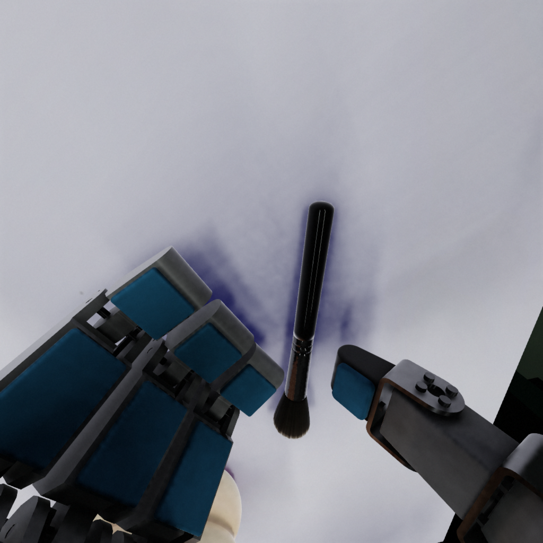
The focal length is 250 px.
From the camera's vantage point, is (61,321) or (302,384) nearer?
(61,321)

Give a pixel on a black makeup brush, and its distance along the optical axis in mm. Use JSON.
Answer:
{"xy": [316, 241], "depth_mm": 111}

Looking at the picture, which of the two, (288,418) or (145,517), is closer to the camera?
(145,517)

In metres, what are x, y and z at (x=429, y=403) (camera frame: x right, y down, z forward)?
(0.058, 0.048, 0.091)

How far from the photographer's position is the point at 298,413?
151mm

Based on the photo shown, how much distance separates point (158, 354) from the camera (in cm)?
10.3

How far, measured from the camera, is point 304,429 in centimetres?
15.6

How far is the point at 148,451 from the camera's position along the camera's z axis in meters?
0.09

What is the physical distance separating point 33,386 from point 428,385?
0.13 m

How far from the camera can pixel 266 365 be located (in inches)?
4.74

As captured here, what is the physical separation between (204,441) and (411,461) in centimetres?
8.4

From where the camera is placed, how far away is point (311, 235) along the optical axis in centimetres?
11.1

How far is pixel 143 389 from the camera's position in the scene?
90mm

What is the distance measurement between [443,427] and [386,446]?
0.03m

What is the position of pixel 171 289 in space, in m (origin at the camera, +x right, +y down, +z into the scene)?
(-0.036, 0.007, 0.088)

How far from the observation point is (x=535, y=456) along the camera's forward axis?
0.07m

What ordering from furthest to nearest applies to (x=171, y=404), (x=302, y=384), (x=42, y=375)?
(x=302, y=384)
(x=171, y=404)
(x=42, y=375)
